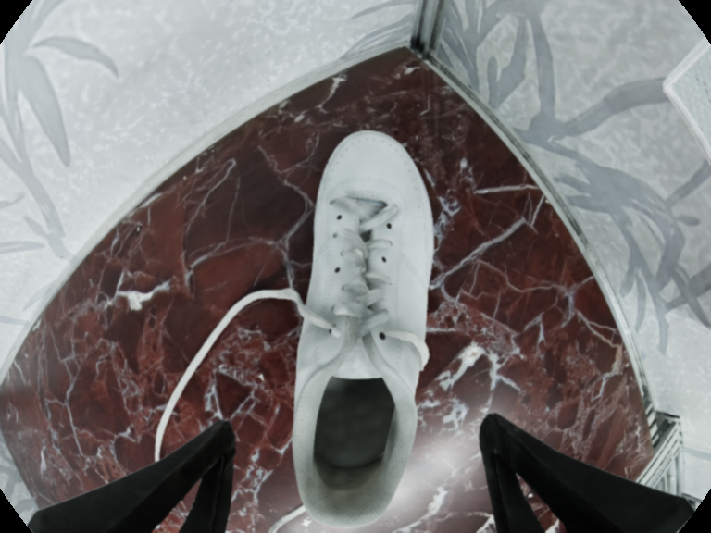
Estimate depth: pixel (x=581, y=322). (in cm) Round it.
about 24 cm
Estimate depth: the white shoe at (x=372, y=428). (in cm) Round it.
about 19 cm
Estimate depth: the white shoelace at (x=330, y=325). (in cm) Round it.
about 13 cm
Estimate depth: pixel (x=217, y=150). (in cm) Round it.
about 27 cm
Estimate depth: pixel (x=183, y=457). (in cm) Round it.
about 6 cm
